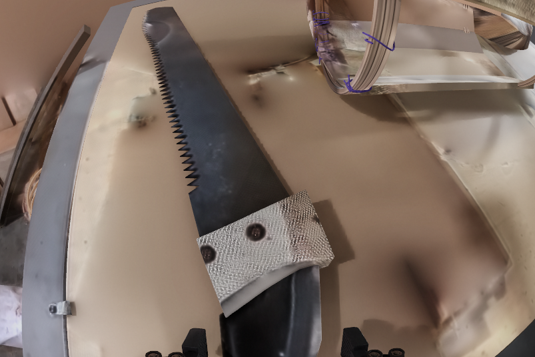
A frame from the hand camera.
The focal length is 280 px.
Give the straight-line distance between the pruning saw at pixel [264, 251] and the tool tip. I need it in mm. Answer: 53 millimetres.
Determine the left-right offset of point [413, 88] from the fingertips. I need it in mm. Answer: Right by 123 millimetres.
What two moves in the plane normal to the approach direction would put the TCP in line with point [230, 255], in mm? Answer: Left by 23 millimetres and up by 45 millimetres.
I need the approach-axis distance from the fingertips to point [413, 88]. I need it in mm. Answer: 88 millimetres.
wrist cam: point [413, 88] above or below the jaws' center line, how far
I need it in mm. Answer: Up by 161 millimetres.
